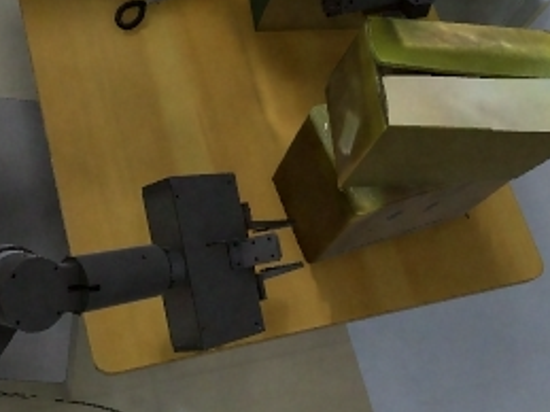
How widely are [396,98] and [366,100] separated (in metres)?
0.032

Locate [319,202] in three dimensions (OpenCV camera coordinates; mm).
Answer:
(46, 0, 717)

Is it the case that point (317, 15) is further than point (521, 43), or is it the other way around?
point (317, 15)

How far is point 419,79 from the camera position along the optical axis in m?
0.602

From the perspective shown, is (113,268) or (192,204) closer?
(113,268)

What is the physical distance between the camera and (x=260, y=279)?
60.8cm

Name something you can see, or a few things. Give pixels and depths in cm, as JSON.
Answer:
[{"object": "cardboard box", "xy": [311, 196], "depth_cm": 73.2}]

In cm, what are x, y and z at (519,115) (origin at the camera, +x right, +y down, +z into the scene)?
(21.3, -7.6, 61.3)

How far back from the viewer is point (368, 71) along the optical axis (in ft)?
2.001

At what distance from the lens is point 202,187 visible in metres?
0.571

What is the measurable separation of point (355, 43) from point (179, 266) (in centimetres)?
27.7

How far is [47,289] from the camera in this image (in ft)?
1.455

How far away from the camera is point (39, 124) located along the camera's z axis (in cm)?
116.5

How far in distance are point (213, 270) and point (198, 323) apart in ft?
0.171

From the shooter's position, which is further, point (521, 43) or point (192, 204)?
point (521, 43)

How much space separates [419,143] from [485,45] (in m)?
0.112

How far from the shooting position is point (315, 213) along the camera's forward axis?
73.2cm

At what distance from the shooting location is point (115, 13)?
2.801ft
